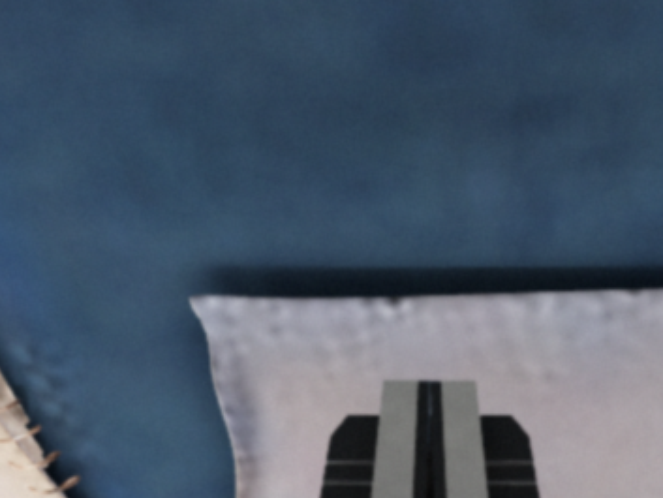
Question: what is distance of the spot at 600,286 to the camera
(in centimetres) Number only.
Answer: 22.6

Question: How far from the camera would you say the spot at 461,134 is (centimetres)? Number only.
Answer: 21.1

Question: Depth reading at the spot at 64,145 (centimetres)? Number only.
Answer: 22.3

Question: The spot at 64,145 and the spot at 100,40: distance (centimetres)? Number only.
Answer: 2.6

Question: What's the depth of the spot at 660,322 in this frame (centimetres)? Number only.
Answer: 21.4

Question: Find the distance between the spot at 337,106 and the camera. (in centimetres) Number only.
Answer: 21.1

